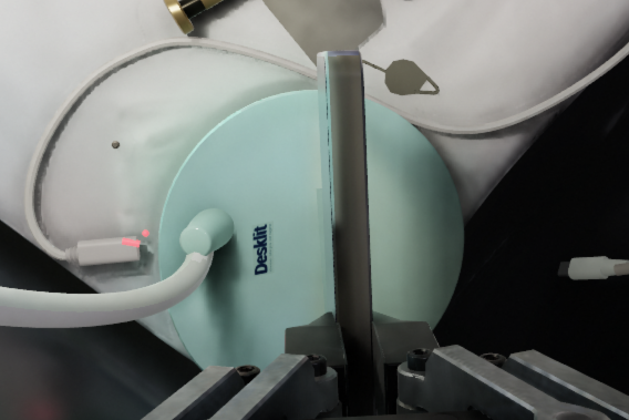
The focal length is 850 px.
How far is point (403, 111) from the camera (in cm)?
33.3
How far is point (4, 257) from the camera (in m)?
0.49
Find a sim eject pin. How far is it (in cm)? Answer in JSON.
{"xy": [411, 80], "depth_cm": 33.5}
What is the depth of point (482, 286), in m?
0.48
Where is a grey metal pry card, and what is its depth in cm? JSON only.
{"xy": [342, 12], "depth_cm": 33.0}
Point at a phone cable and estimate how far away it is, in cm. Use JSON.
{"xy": [597, 265], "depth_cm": 34.1}
